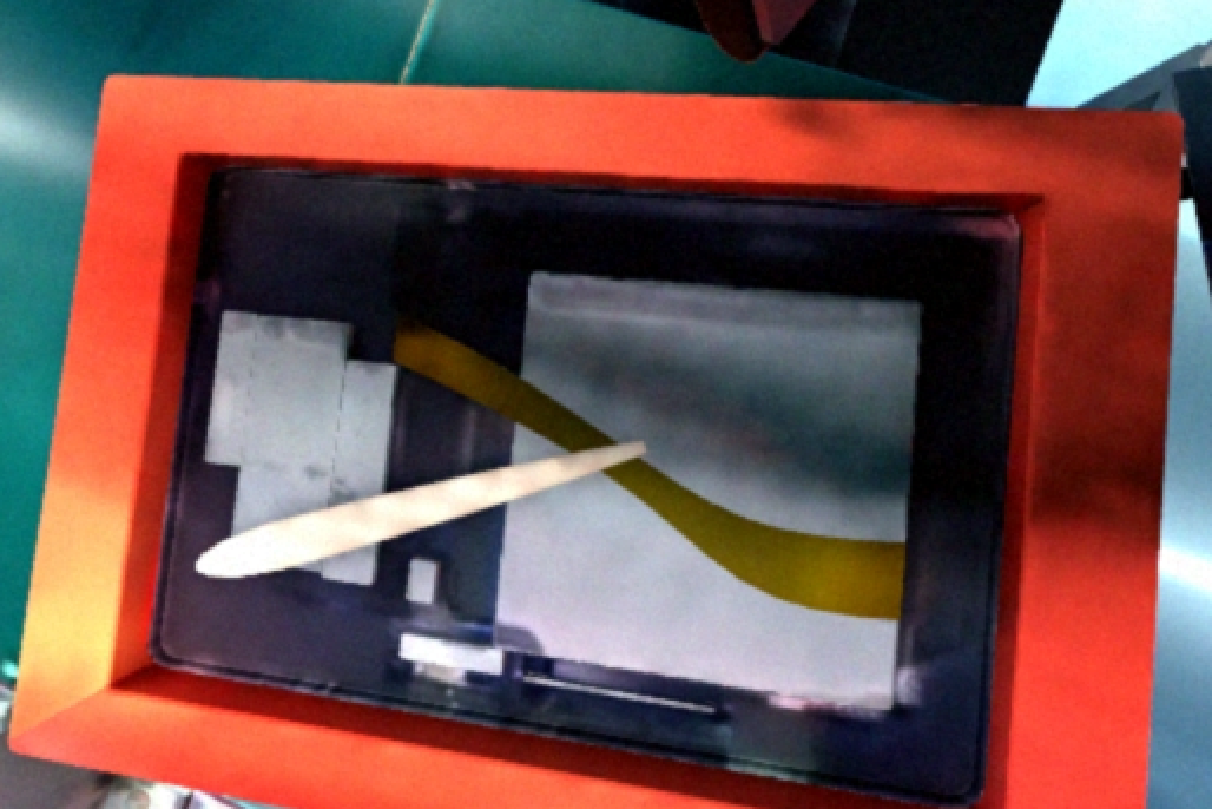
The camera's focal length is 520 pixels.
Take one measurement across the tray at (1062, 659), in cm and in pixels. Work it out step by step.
True size: about 32.5 cm
Opposite edges: (51, 439), (1164, 478)
Size in the image = sqrt((1164 - 51)^2 + (478 - 439)^2) = 1114 px
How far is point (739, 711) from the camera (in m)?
0.15
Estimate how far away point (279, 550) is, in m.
0.16
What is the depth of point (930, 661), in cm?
14.7
